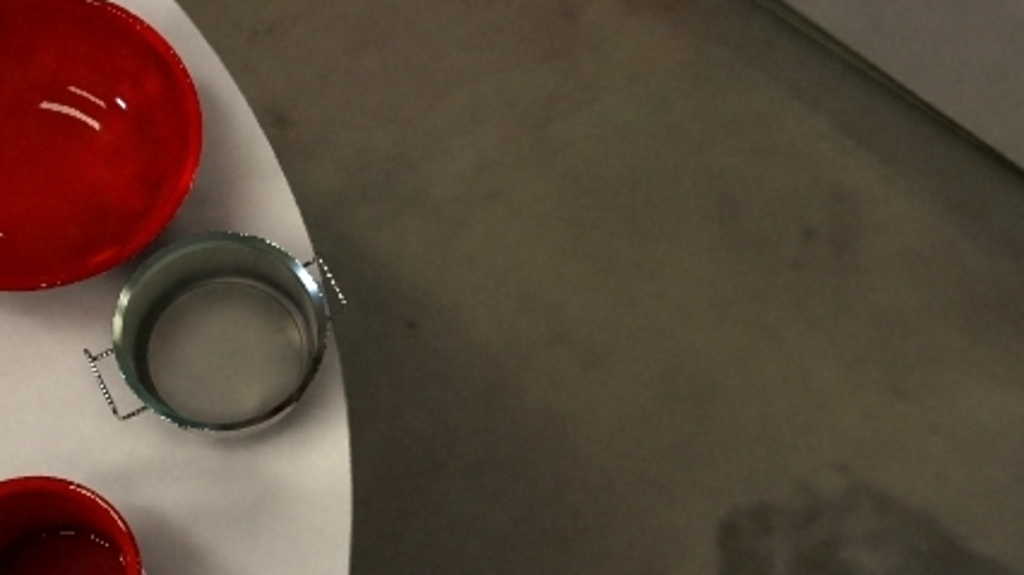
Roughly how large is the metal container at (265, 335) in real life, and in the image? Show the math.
True span ≈ 10.1 cm
Opposite edges: (113, 313), (324, 354)
Span in pixels = √((324 - 113)² + (354 - 313)²) = 215 px
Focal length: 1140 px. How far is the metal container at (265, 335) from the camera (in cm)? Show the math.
Depth = focal length · true span / span in pixels = 1140 · 10.1 / 215 = 53.6 cm
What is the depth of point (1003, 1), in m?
1.353
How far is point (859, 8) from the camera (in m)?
1.490
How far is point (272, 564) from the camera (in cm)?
54.6
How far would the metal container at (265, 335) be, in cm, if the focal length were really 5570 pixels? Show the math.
Depth = focal length · true span / span in pixels = 5570 · 10.1 / 215 = 261.7 cm
